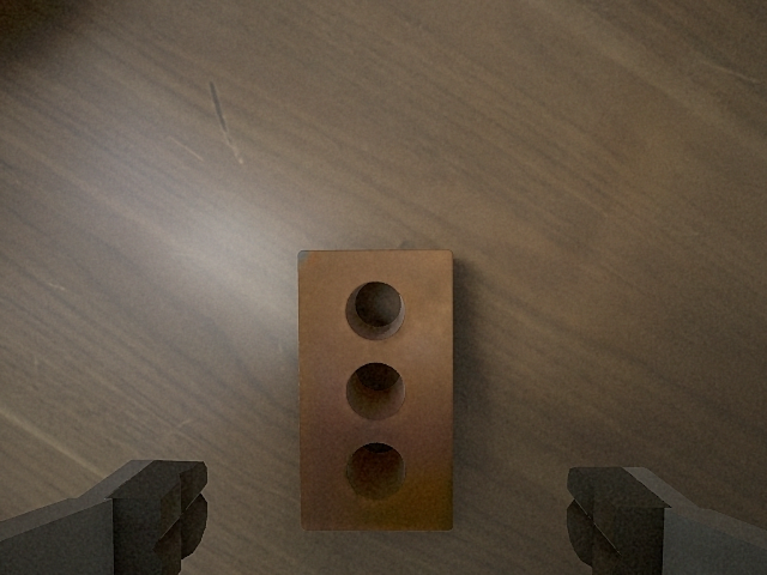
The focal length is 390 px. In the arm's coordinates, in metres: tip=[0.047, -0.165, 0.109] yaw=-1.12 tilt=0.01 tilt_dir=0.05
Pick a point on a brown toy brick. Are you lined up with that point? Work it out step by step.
Brown toy brick: at (355, 480)
Going straight down, the gripper lands at: (386, 382)
Error right in the image ~ -0.012 m
Error up in the image ~ -0.029 m
Image right, in the arm's axes = (cos(yaw), sin(yaw)) = (cos(-1.12), sin(-1.12)) = (0.436, -0.900)
Image up, in the arm's axes = (-sin(yaw), cos(yaw)) = (0.900, 0.436)
Move = error right * image right + error up * image up = -0.012 * (0.436, -0.900) + (-0.029) * (0.900, 0.436) = (-0.031, -0.002) m
Target = tip + move = (0.047, -0.165) + (-0.031, -0.002) = (0.016, -0.167) m
Length of the move = sqrt((-0.031)**2 + (-0.002)**2) = 0.031 m
Lined up (within 0.02 m)? 0.031 >= 0.02, so no
